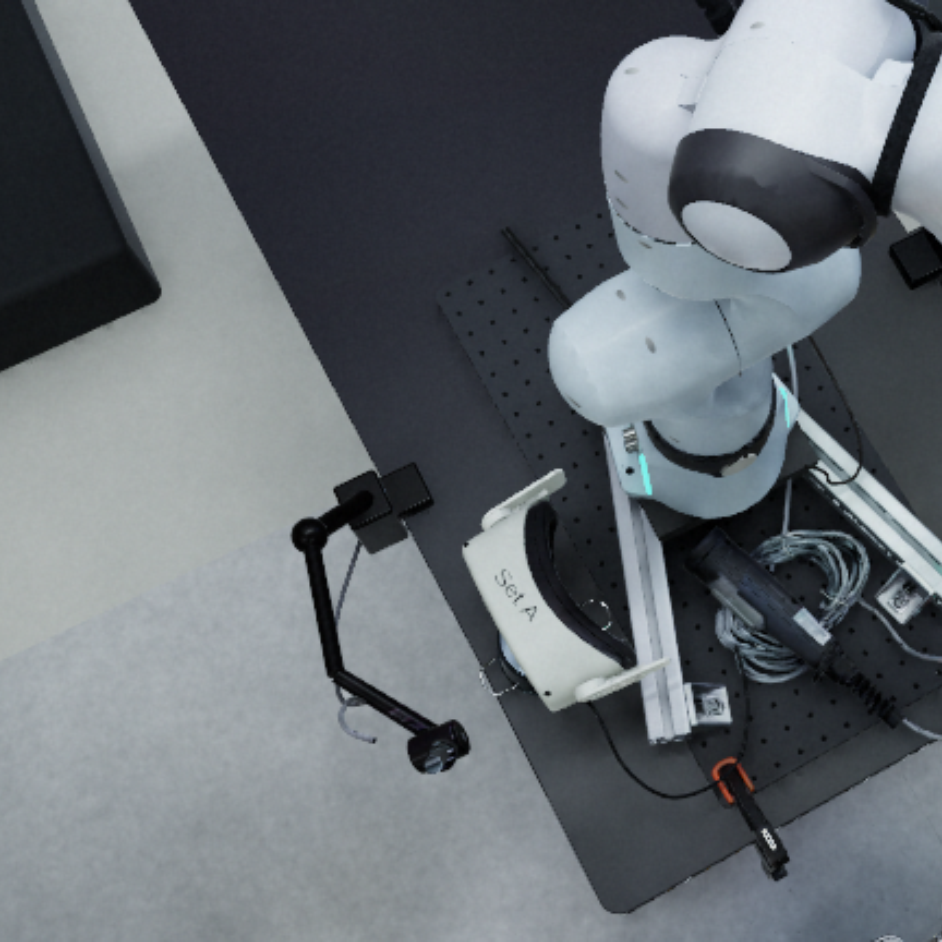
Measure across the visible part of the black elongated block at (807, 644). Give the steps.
True size ~ 24.8 cm
Edges: (697, 544), (896, 726)
Apparent size = sqrt((896 - 697)**2 + (726 - 544)**2) = 270 px
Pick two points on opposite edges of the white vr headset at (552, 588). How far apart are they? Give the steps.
True size ~ 20.3 cm
Edges: (503, 503), (612, 693)
Apparent size = sqrt((612 - 503)**2 + (693 - 503)**2) = 219 px
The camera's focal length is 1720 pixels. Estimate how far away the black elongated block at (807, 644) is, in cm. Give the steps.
Depth = focal length * true size / apparent size = 1720 * 24.8 / 270 = 158.0 cm
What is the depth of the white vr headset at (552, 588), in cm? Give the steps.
Depth = focal length * true size / apparent size = 1720 * 20.3 / 219 = 159.4 cm
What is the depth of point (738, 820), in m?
1.603
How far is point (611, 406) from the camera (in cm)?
128.5
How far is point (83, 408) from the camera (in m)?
2.505
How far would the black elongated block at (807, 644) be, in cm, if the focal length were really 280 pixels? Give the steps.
Depth = focal length * true size / apparent size = 280 * 24.8 / 270 = 25.7 cm
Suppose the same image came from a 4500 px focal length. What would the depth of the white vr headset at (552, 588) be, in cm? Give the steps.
Depth = focal length * true size / apparent size = 4500 * 20.3 / 219 = 417.1 cm
